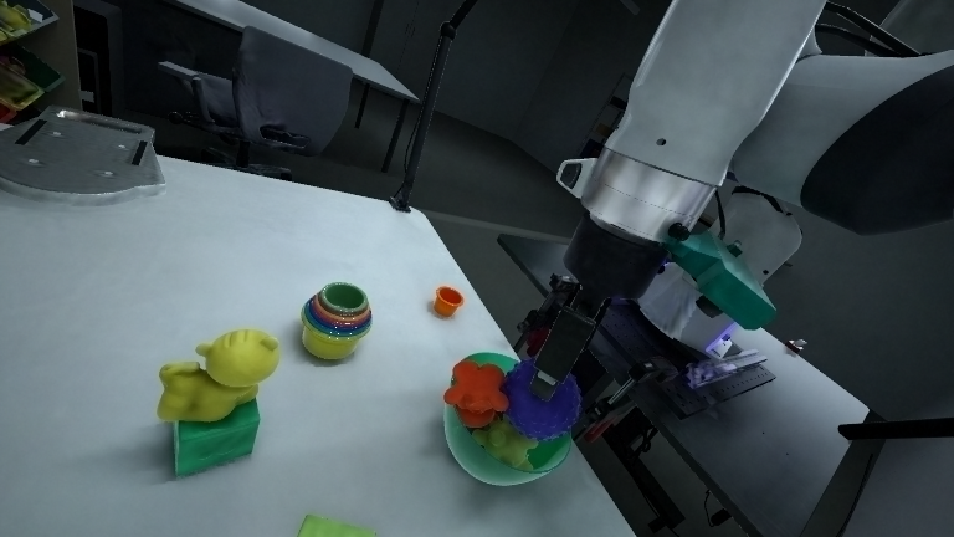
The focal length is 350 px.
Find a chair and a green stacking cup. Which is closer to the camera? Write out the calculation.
Chair: pixel (282, 111), depth ~ 142.6 cm
Green stacking cup: pixel (339, 297), depth ~ 45.2 cm
Comparison: 45.2 < 142.6
Closer: green stacking cup
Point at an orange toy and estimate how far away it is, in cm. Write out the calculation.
Location: (485, 383)
Endpoints: (476, 362), (476, 427)
Apparent span = 427 - 362 = 65 px
Actual span ~ 7.3 cm
Depth = focal length * actual span / apparent span = 350 * 7.3 / 65 = 39.3 cm
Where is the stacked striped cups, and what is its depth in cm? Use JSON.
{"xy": [313, 338], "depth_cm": 41.9}
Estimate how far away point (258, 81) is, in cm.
133.2
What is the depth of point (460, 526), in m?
0.348
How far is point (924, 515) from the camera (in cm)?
127.7
